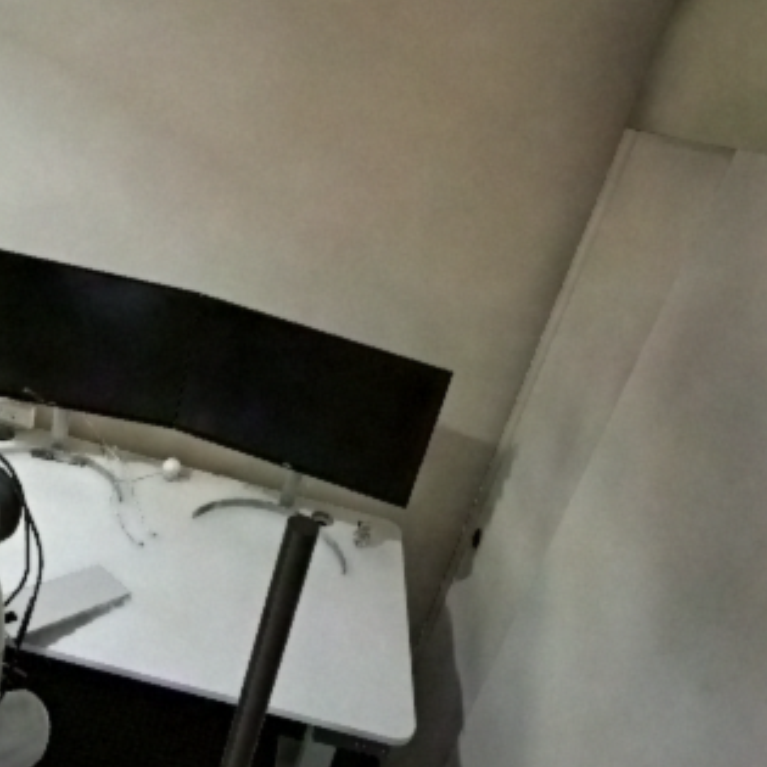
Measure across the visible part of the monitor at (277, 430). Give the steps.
Physical span ≈ 60.8 cm
Edges: (180, 400), (418, 474)
Apparent span = √((418 − 180)² + (474 − 400)²) = 249 px
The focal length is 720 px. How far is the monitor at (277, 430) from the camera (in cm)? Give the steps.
Distance from the camera = focal length × physical span / apparent span = 720 × 60.8 / 249 = 175.8 cm
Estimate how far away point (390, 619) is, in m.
1.658
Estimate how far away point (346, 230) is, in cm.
176.1
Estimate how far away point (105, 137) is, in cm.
173.0
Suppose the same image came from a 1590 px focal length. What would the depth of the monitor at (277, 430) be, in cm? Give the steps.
Distance from the camera = focal length × physical span / apparent span = 1590 × 60.8 / 249 = 388.2 cm
